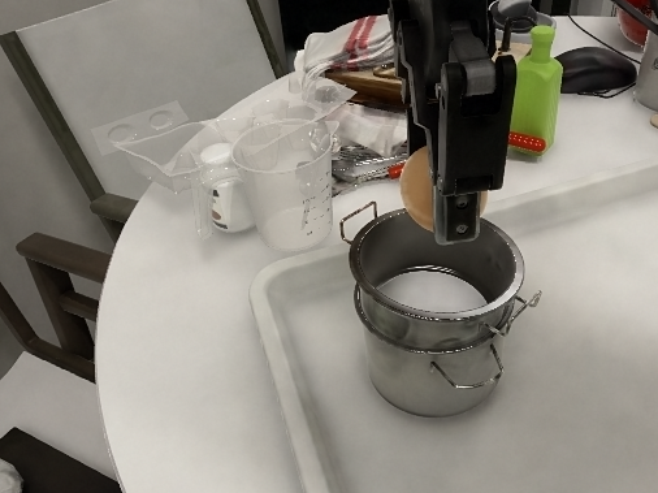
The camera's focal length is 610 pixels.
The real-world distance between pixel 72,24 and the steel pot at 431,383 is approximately 85.5 cm.
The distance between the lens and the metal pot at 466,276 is 39.7 cm.
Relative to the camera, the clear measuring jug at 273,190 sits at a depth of 47.0 cm.
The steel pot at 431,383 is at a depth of 35.1 cm.
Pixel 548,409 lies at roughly 36.9 cm from the camera.
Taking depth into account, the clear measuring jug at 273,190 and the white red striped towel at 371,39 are 27.2 cm apart.
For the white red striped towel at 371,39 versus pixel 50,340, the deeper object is pixel 50,340.
